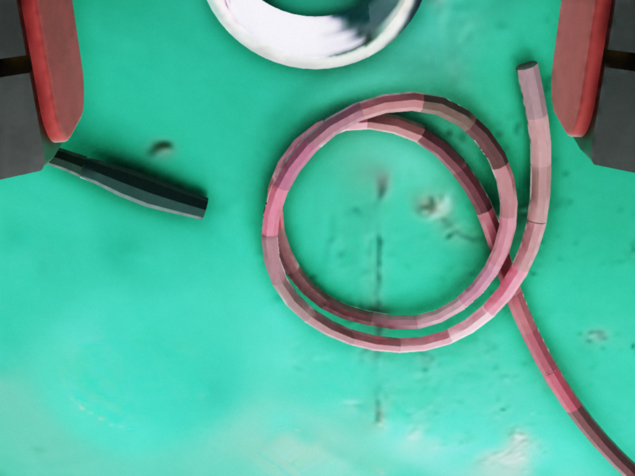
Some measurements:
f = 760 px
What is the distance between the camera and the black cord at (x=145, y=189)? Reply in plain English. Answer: Depth: 207 mm.
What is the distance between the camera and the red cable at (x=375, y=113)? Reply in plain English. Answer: Depth: 194 mm.
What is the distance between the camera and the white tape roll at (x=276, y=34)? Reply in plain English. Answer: Depth: 184 mm.
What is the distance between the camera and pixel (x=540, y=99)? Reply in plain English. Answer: Depth: 199 mm.
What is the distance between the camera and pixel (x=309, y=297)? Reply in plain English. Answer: Depth: 228 mm.
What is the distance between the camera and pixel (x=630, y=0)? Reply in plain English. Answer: Depth: 122 mm.
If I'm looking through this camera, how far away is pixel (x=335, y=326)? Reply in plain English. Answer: The depth is 226 mm.
